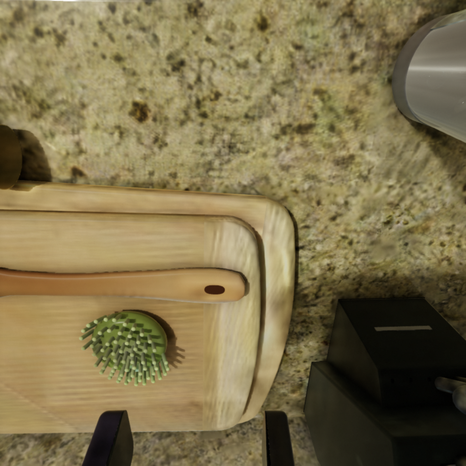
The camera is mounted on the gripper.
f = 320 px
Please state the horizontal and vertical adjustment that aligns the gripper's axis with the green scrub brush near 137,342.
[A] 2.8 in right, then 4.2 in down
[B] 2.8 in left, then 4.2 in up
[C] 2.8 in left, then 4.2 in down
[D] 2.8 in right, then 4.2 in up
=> [C]
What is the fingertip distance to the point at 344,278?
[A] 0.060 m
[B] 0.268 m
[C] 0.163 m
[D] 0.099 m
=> [B]
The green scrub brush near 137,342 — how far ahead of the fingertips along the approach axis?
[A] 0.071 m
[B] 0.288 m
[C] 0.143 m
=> [C]
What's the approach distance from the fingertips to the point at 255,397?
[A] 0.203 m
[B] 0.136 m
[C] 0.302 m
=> [A]
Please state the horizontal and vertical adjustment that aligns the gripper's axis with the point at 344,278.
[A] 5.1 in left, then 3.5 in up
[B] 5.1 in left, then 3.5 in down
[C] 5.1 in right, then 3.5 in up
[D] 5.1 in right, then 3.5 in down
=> [D]
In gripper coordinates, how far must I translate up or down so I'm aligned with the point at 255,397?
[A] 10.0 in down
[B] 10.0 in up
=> [A]
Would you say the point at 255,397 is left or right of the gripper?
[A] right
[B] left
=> [A]
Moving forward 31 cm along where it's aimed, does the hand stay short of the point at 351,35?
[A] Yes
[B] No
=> [B]
